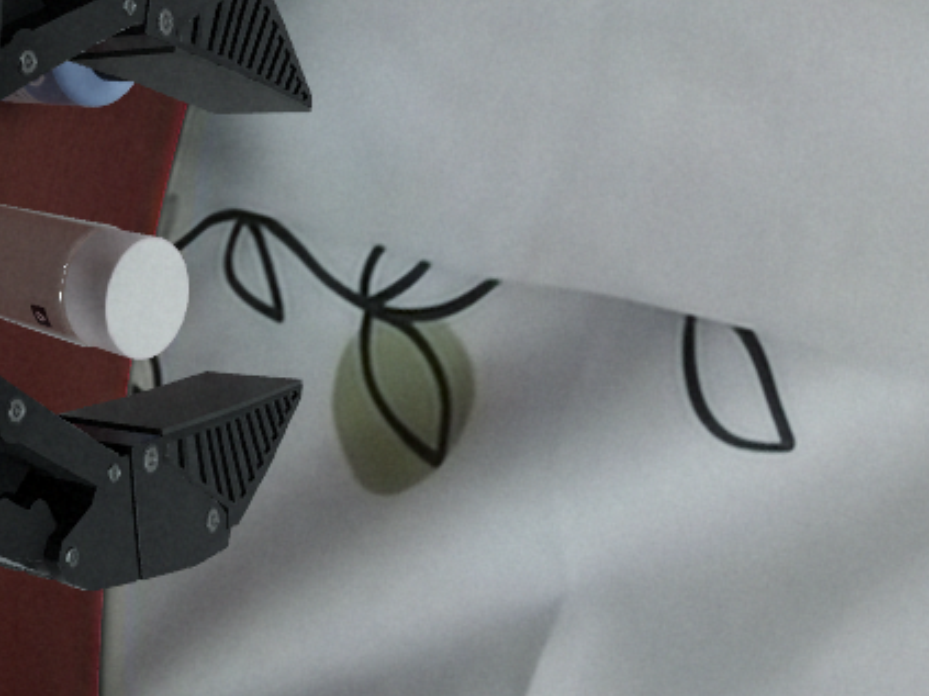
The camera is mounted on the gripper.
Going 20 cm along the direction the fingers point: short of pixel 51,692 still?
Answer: no
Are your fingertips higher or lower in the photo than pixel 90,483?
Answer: higher
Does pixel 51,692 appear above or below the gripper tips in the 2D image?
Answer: below
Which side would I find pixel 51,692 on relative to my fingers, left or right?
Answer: left
